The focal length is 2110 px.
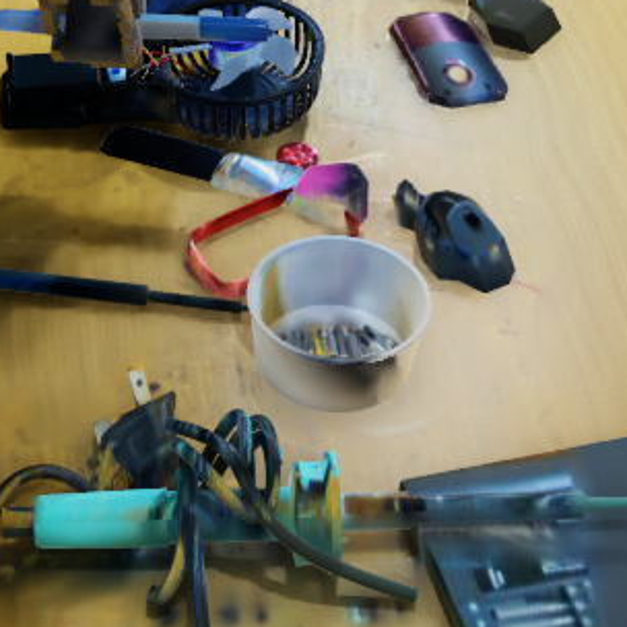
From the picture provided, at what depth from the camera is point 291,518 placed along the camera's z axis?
0.713m

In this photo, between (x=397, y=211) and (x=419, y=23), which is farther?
(x=419, y=23)

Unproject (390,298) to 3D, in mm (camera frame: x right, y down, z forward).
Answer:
(30, -6, 809)

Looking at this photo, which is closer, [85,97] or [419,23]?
[85,97]

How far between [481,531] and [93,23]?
0.231 meters

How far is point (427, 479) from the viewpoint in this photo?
75.0 cm

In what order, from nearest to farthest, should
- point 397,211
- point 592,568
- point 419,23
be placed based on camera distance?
point 592,568 → point 397,211 → point 419,23

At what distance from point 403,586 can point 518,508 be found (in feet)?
0.159

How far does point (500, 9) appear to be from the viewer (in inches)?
37.48

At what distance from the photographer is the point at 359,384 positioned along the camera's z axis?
769 millimetres

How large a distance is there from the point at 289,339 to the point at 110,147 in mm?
136

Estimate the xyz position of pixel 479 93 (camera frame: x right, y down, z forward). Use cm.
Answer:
(7.3, -9.6, 92.3)

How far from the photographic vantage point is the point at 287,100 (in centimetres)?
90.9

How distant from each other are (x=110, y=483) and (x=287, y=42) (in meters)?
0.237

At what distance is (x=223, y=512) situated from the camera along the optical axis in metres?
0.713

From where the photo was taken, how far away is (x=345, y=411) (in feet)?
2.561

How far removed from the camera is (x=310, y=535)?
0.708m
